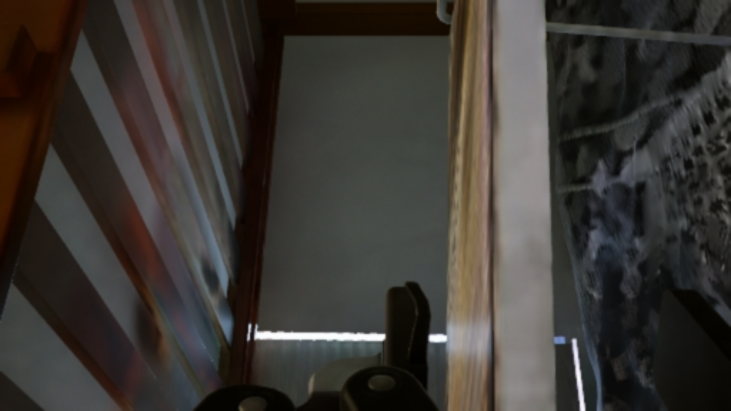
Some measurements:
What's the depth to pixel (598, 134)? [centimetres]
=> 144.2 cm
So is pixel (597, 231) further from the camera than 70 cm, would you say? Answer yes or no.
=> yes
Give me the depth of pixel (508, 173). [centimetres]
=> 18.7 cm
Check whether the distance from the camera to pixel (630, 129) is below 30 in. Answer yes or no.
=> no
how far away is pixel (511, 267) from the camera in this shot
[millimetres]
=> 180 mm
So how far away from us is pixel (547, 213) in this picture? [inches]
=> 7.2 in
